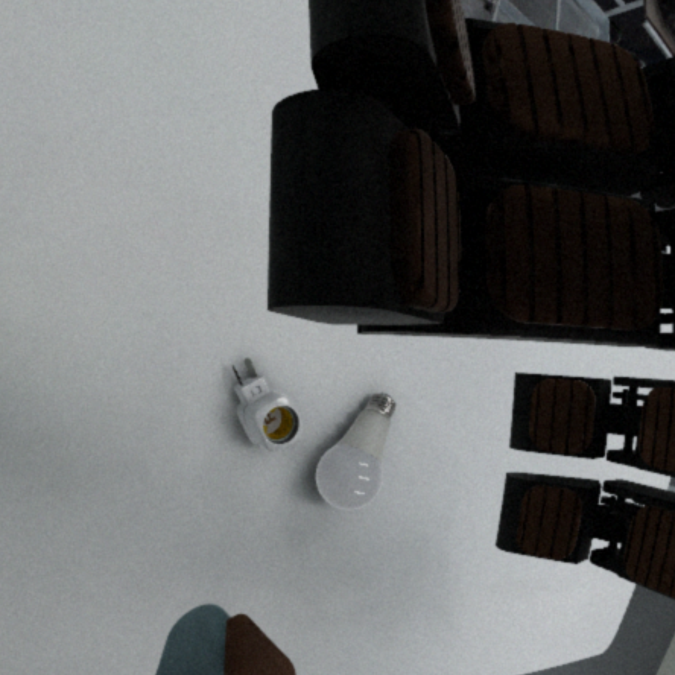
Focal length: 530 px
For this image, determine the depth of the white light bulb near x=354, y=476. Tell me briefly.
Depth: 0.435 meters.

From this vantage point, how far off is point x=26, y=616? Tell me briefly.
Approximately 0.342 meters.

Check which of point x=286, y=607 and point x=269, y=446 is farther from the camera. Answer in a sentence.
My answer is point x=286, y=607.

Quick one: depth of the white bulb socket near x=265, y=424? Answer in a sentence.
It's 0.437 meters away.

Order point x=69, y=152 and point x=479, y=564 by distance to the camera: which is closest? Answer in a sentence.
Point x=69, y=152 is closest.

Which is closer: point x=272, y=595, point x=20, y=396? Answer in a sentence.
The nearer one is point x=20, y=396.

